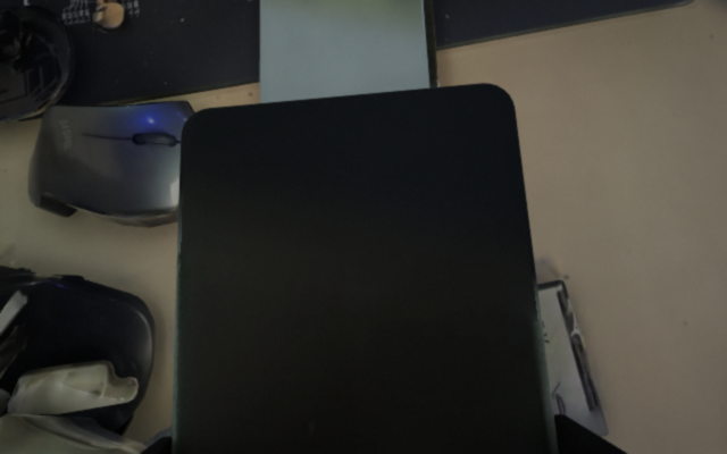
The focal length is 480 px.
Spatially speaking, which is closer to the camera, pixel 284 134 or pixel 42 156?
pixel 284 134

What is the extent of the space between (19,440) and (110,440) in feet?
0.104

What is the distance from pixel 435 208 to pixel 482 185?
12 millimetres

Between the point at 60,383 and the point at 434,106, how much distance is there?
0.150 m

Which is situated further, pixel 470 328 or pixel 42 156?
pixel 42 156

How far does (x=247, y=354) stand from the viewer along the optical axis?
0.103 metres

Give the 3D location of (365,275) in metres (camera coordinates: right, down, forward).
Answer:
(0.000, 0.011, 0.107)

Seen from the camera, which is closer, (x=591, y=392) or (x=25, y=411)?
(x=25, y=411)

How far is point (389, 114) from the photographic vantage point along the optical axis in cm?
11.5

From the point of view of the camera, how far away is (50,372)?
162mm

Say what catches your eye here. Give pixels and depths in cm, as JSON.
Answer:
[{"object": "grey computer mouse", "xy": [138, 139], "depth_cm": 19.4}]

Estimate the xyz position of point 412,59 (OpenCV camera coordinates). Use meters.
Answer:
(0.021, -0.072, 0.207)

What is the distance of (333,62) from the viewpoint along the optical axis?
20.7 cm

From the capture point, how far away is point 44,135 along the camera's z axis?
18.8 cm

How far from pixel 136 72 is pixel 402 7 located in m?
0.127

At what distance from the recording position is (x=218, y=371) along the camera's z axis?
0.102 m

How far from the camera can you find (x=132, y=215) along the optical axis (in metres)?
0.196

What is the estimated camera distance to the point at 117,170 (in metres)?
0.191
